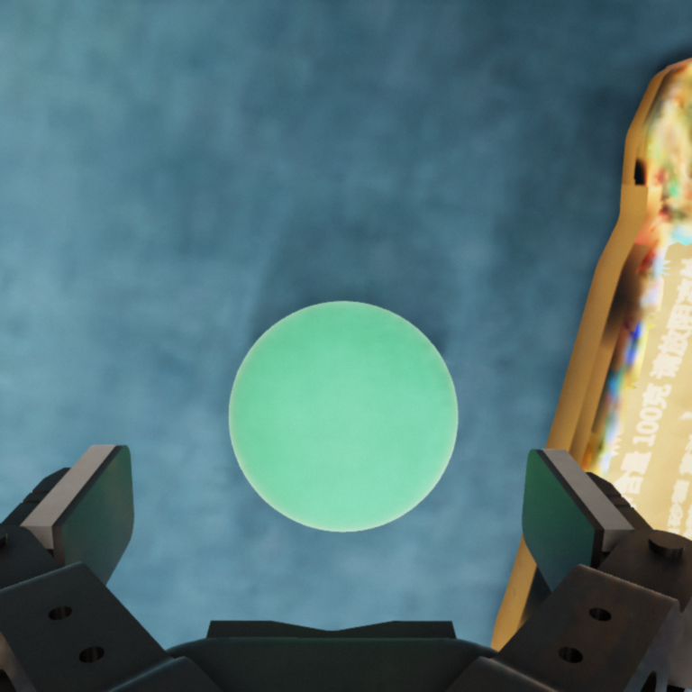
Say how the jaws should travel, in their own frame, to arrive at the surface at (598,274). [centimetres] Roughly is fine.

To get to the surface at (598,274): 8 cm right, 4 cm up and 7 cm forward.

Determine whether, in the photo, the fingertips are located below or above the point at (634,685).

The fingertips appear above the point at (634,685) in the photo.

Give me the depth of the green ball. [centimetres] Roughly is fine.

Roughly 16 cm.

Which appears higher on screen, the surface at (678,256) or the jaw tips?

The surface at (678,256) is higher in the 2D image.

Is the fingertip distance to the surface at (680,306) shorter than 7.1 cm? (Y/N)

N.

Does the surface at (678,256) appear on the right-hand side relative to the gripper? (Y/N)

Y.

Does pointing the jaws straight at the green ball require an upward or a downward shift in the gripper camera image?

Direction: up.

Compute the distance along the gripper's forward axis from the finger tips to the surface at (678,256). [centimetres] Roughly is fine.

The surface at (678,256): 4 cm.

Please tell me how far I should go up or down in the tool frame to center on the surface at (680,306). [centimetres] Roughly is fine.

For the arm to point straight at the surface at (680,306), its up/down shift in the gripper's frame is 3 cm up.

